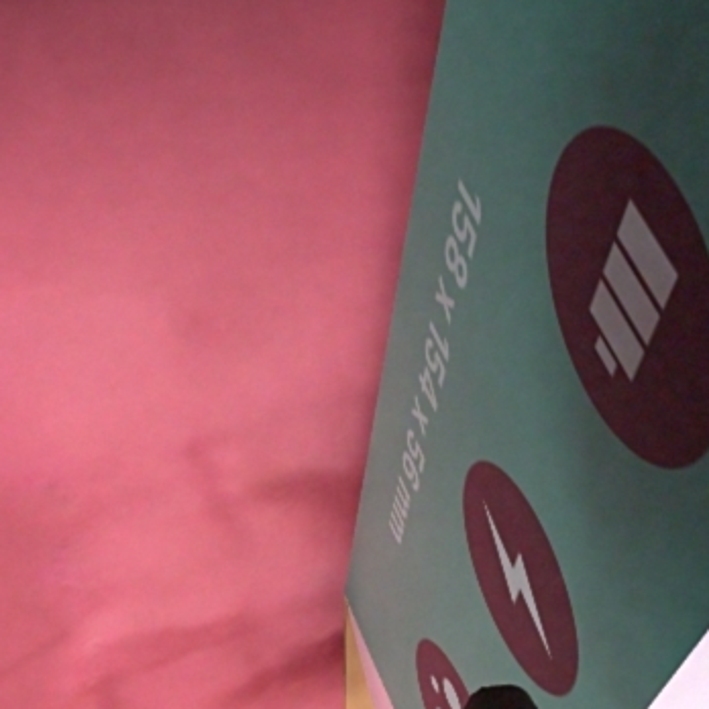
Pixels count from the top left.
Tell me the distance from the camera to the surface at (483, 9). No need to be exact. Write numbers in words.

Eleven centimetres.

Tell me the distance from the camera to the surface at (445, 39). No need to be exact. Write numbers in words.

Eleven centimetres.

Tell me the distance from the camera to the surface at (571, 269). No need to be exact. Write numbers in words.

Ten centimetres.

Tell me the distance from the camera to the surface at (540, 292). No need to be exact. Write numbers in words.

Eleven centimetres.

